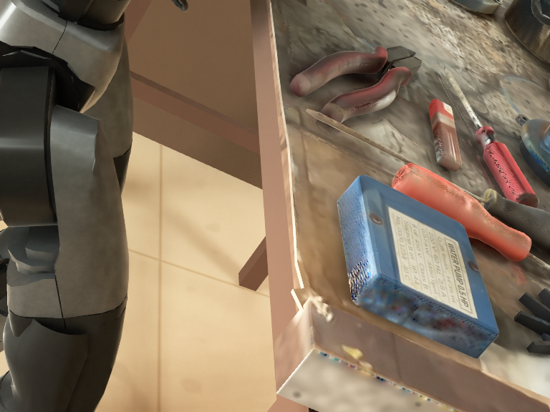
Depth of the blue terminal box lid at [430, 251] from the viewer? Give it in mm. Answer in JSON.
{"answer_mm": 622}
how far away is the black fan impeller at [537, 308] from the camera in this shot
Give it in mm. Answer in JSON.
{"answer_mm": 681}
How far back from the lens is the spot at pixel [59, 159]? Give it in mm. Answer in JSON.
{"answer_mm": 830}
